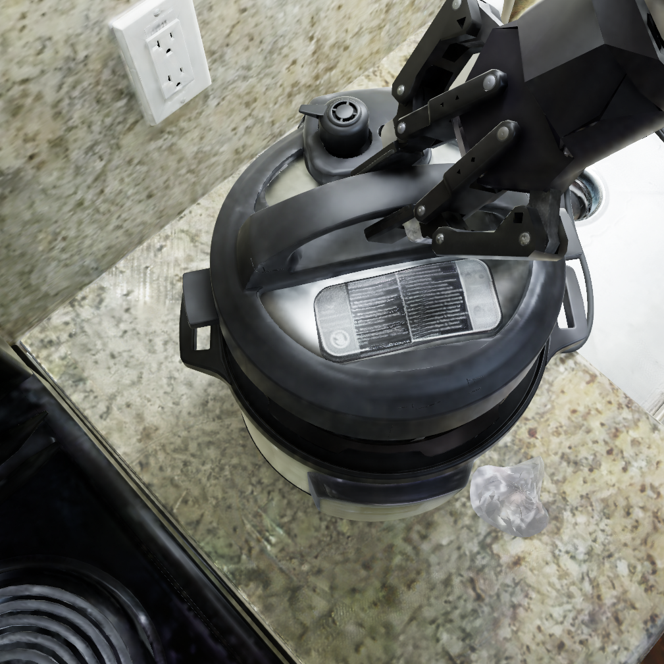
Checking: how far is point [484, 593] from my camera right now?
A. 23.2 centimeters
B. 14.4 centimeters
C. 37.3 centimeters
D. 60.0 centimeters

D.

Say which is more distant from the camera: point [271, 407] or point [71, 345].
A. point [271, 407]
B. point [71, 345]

B.

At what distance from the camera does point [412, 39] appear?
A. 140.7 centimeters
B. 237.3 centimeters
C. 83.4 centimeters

C.

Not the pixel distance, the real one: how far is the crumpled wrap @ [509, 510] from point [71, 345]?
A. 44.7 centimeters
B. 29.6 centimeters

A.

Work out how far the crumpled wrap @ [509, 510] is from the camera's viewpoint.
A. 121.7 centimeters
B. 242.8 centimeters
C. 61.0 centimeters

C.

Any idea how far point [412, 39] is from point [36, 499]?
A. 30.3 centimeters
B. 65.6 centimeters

B.

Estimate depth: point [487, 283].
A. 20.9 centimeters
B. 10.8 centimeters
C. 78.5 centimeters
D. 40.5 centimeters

D.

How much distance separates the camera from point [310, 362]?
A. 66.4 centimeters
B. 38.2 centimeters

B.

